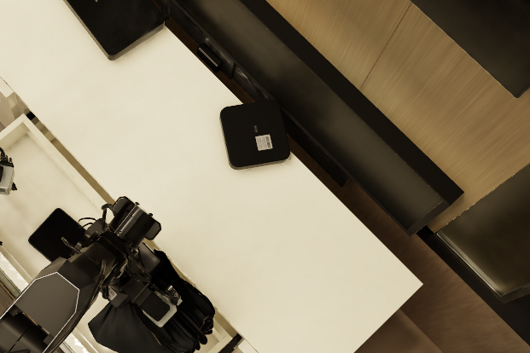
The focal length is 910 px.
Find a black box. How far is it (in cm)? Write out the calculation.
Location: (264, 127)
Edge pixels: (248, 103), (261, 166)
Span in pixels = √((261 - 248)² + (166 - 103)²) = 64 px
Actual span ≈ 11.6 cm
Depth = focal length · actual span / span in pixels = 910 · 11.6 / 64 = 164.9 cm
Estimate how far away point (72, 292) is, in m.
1.12
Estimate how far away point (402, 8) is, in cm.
115.8
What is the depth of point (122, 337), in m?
1.49
